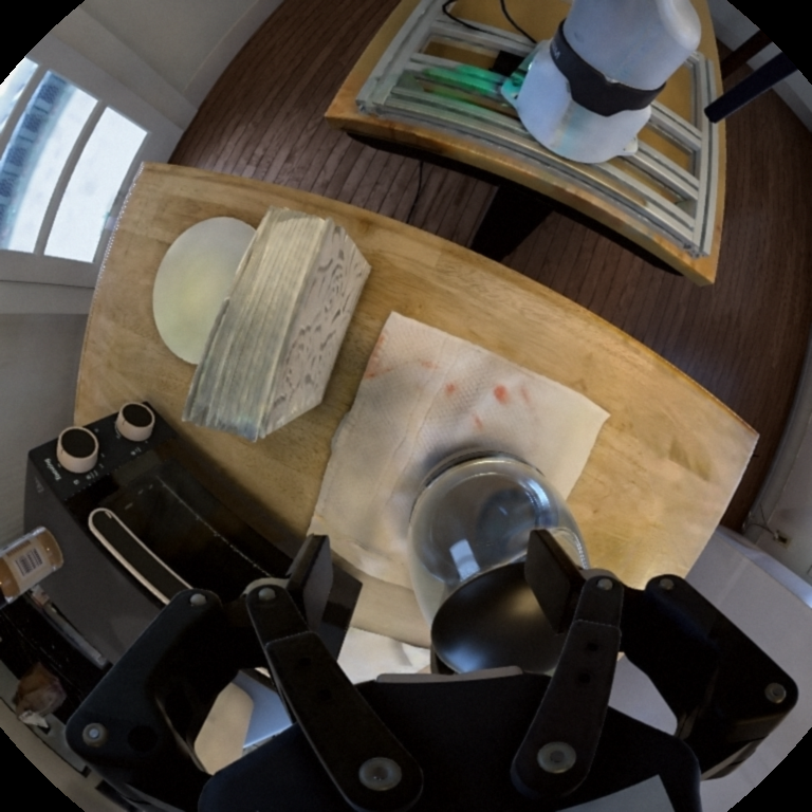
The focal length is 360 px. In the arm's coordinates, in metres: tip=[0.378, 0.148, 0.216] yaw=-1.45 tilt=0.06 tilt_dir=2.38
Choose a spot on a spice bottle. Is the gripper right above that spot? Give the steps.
Spice bottle: pixel (32, 556)
Spot straight below the gripper: (425, 417)
Gap right in the picture ≈ -0.341 m
Gap up in the picture ≈ -0.087 m
Picture right, in the arm's axes = (cos(yaw), sin(yaw)) = (cos(-1.45), sin(-1.45)) = (0.121, -0.993)
Picture up, in the arm's axes = (-sin(yaw), cos(yaw)) = (0.993, 0.121)
Move = gap right * picture right + gap up * picture up = -0.341 * (0.121, -0.993) + (-0.087) * (0.993, 0.121) = (-0.128, 0.328) m
Target = tip + move = (0.378, 0.148) + (-0.128, 0.328) = (0.250, 0.476) m
Length of the move = sqrt((-0.128)^2 + 0.328^2) = 0.352 m
Lined up (within 0.02 m)? 0.352 >= 0.02, so no
